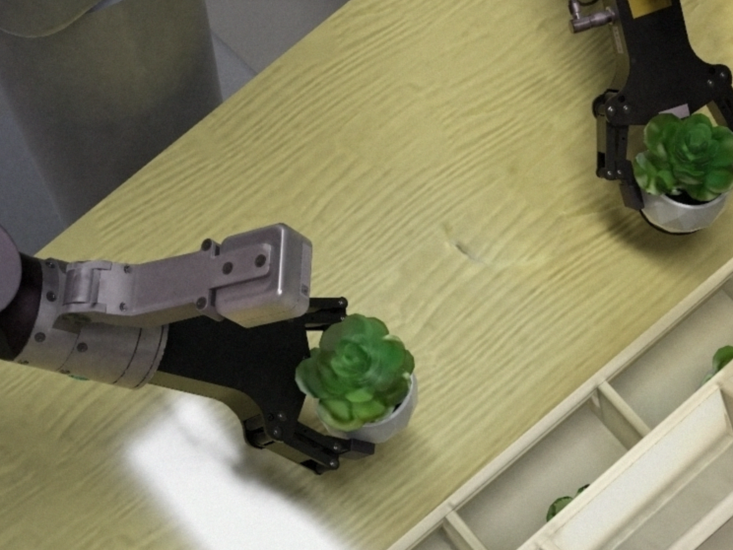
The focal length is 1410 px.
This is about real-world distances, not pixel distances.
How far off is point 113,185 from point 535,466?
1.377 ft

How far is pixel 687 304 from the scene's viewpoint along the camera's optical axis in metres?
0.922

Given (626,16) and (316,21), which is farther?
(316,21)

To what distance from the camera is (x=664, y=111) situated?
0.917m

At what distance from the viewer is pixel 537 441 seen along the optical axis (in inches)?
35.56

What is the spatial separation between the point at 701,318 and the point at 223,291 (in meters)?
0.413

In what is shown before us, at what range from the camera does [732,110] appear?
3.062 ft

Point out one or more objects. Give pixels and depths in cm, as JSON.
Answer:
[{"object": "green succulent", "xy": [692, 175], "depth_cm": 89.3}]

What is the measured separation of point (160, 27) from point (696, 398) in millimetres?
450

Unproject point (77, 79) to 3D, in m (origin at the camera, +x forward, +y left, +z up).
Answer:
(0.969, 0.199, 0.135)

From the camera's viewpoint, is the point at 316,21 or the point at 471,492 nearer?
the point at 471,492

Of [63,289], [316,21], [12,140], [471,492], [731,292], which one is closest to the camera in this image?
[63,289]

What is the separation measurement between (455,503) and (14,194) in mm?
845

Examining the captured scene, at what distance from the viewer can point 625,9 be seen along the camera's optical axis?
0.900 m

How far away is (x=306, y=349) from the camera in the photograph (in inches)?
32.45

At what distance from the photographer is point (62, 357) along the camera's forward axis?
734 mm

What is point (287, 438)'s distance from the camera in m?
0.799

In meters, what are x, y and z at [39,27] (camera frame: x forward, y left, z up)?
(0.875, 0.203, 0.154)
